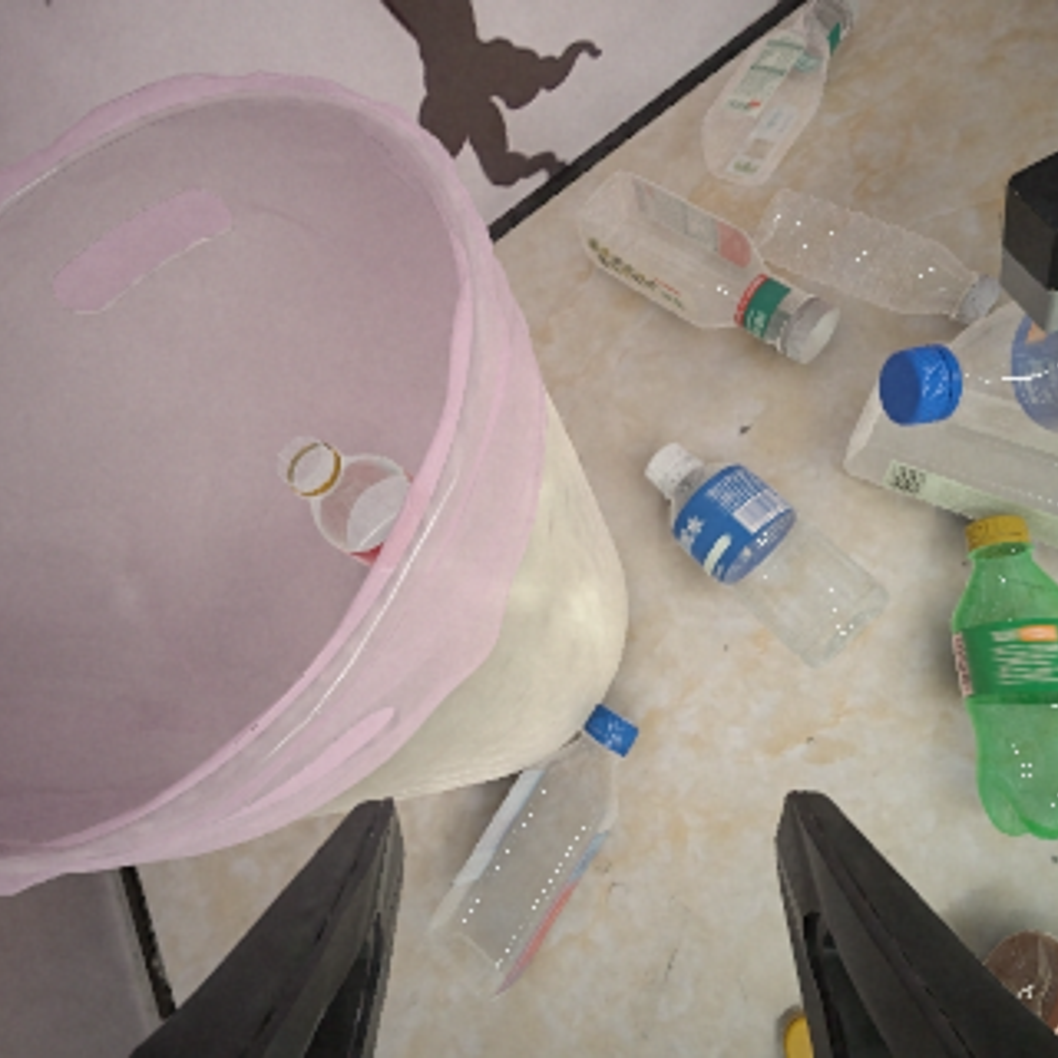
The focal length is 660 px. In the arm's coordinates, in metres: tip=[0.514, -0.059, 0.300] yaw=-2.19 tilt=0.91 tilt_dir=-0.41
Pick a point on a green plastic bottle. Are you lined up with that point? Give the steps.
Green plastic bottle: at (1006, 639)
Where the gripper would land if lowered vertically: (720, 788)
Offset right in the image ≈ 0.146 m
Offset up in the image ≈ 0.069 m
Image right, in the arm's axes = (cos(yaw), sin(yaw)) = (cos(-2.19), sin(-2.19)) = (-0.580, -0.814)
Image up, in the arm's axes = (-sin(yaw), cos(yaw)) = (0.814, -0.580)
Move = offset right · image right + offset up · image up = 0.146 · (-0.580, -0.814) + 0.069 · (0.814, -0.580) = (-0.029, -0.159) m
Target = tip + move = (0.514, -0.059) + (-0.029, -0.159) = (0.485, -0.218) m
Distance to move = √((-0.029)² + (-0.159)²) = 0.162 m
Lined up (within 0.02 m)? 0.162 ≥ 0.02, so no
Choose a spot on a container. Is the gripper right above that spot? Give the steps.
Container: at (137, 659)
Where the gripper would land if lowered vertically: (720, 788)
Offset right in the image ≈ -0.254 m
Offset up in the image ≈ 0.058 m
Image right, in the arm's axes = (cos(yaw), sin(yaw)) = (cos(-2.19), sin(-2.19)) = (-0.580, -0.814)
Image up, in the arm's axes = (-sin(yaw), cos(yaw)) = (0.814, -0.580)
Move = offset right · image right + offset up · image up = -0.254 · (-0.580, -0.814) + 0.058 · (0.814, -0.580) = (0.195, 0.173) m
Target = tip + move = (0.514, -0.059) + (0.195, 0.173) = (0.709, 0.114) m
Distance to move = √(0.195² + 0.173²) = 0.261 m
Lined up (within 0.02 m)? 0.261 ≥ 0.02, so no
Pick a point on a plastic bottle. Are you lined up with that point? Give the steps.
Plastic bottle: at (514, 851)
Where the gripper would land if lowered vertically: (720, 788)
Offset right in the image ≈ -0.108 m
Offset up in the image ≈ -0.031 m
Image right, in the arm's axes = (cos(yaw), sin(yaw)) = (cos(-2.19), sin(-2.19)) = (-0.580, -0.814)
Image up, in the arm's axes = (-sin(yaw), cos(yaw)) = (0.814, -0.580)
Move = offset right · image right + offset up · image up = -0.108 · (-0.580, -0.814) + (-0.031) · (0.814, -0.580) = (0.037, 0.106) m
Target = tip + move = (0.514, -0.059) + (0.037, 0.106) = (0.551, 0.047) m
Distance to move = √(0.037² + 0.106²) = 0.112 m
Lined up (within 0.02 m)? 0.112 ≥ 0.02, so no
